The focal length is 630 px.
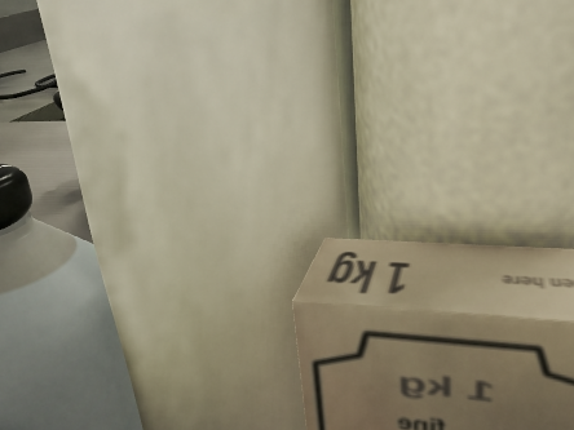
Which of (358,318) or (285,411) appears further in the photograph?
(285,411)

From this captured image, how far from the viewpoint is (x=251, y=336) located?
206 mm

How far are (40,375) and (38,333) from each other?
1.5 cm

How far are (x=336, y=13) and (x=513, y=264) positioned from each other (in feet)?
0.327

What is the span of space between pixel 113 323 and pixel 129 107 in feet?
0.339

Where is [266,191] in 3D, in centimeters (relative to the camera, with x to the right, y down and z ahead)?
(-0.6, -0.7, 18.9)

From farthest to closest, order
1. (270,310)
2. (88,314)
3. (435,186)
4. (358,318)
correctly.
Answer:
1. (88,314)
2. (270,310)
3. (435,186)
4. (358,318)

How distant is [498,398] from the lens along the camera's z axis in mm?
157

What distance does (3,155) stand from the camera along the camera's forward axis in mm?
918

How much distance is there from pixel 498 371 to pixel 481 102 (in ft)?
0.225

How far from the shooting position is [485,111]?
0.549ft

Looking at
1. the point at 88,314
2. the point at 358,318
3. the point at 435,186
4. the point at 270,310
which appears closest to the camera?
the point at 358,318

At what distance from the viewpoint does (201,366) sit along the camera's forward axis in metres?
0.209

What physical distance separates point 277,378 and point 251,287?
0.038 metres

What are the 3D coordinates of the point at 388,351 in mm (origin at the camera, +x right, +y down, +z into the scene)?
(26, 35, 160)

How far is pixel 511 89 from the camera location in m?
0.163

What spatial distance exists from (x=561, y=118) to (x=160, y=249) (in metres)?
0.119

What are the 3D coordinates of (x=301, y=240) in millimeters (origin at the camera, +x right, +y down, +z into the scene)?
(5, 8, 203)

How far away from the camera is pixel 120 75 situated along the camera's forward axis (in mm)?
171

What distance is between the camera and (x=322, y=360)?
0.550ft

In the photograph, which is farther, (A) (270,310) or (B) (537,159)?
(A) (270,310)

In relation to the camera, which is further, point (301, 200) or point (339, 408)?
point (301, 200)

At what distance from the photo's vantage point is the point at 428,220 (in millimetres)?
190
